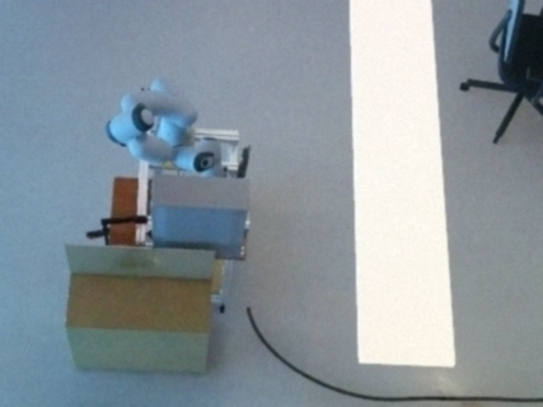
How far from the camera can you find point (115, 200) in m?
4.642

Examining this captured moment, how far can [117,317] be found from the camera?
456.2cm

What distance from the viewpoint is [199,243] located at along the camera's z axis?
4434mm

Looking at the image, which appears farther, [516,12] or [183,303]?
[516,12]

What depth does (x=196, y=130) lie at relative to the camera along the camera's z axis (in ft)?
15.942

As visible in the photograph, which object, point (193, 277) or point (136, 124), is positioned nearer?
point (136, 124)

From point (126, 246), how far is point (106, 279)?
19.9 centimetres

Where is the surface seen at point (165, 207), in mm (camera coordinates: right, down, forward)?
(-417, 18, 4134)

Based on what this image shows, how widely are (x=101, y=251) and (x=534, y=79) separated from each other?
7.604ft

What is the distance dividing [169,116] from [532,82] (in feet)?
6.870

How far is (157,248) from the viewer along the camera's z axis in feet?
14.392

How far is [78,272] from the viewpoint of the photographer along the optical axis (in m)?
4.636

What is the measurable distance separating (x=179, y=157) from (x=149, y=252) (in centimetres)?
42.5

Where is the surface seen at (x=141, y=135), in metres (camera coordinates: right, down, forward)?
(-0.519, -0.272, 4.183)

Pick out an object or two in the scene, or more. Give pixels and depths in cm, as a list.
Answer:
- cardboard (153, 310): 459.0 cm

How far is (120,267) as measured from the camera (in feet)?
15.015

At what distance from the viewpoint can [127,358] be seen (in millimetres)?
4895

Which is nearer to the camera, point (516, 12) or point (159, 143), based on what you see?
point (159, 143)
